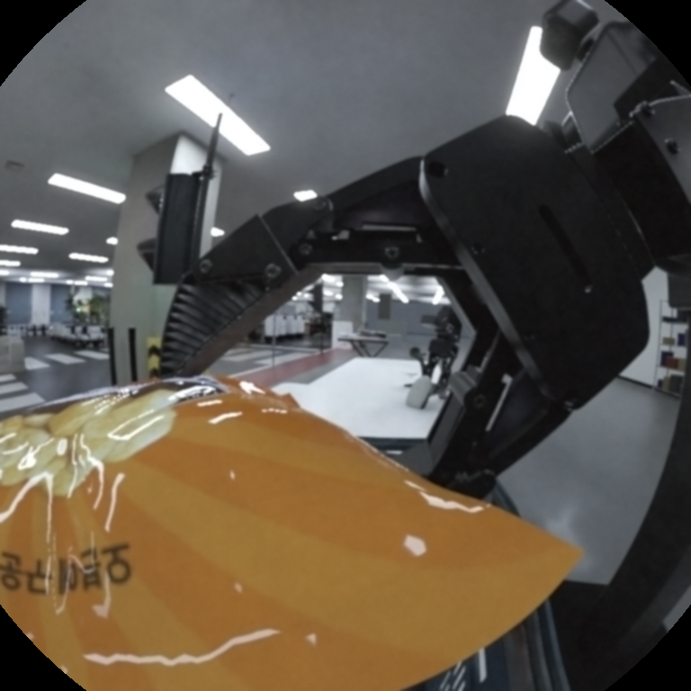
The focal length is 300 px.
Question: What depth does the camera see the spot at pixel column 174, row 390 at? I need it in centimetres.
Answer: 6.6 cm.

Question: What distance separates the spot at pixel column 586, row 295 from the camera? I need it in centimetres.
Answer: 6.0 cm.

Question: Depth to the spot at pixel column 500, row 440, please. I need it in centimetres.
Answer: 8.7 cm.

